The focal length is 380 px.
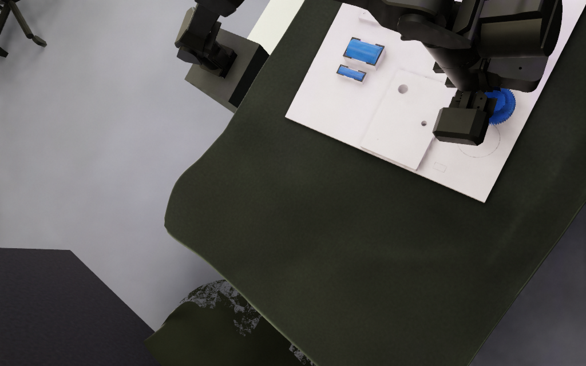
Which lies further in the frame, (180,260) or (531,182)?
(180,260)

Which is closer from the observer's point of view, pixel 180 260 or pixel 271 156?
pixel 271 156

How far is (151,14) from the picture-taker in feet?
6.663

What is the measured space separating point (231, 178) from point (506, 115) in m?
0.497

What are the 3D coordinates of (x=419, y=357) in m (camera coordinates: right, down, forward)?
(0.194, 0.269, 0.586)

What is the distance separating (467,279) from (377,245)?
14.4 centimetres

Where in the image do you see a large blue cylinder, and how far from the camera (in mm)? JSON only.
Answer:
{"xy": [354, 48], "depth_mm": 682}

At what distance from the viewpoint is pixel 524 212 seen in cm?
57.1

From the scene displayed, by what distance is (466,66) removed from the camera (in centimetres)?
44.6

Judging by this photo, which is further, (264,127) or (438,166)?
(264,127)

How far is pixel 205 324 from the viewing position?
1528 millimetres

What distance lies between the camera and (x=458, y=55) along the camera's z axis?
42.7 centimetres

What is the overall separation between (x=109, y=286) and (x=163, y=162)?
2.095 ft

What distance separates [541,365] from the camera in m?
1.128

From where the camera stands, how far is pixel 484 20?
377 mm

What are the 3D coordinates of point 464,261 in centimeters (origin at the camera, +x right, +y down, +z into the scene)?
(26.5, 12.0, 58.7)

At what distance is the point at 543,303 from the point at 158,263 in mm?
1475

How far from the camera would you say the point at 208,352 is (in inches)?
58.61
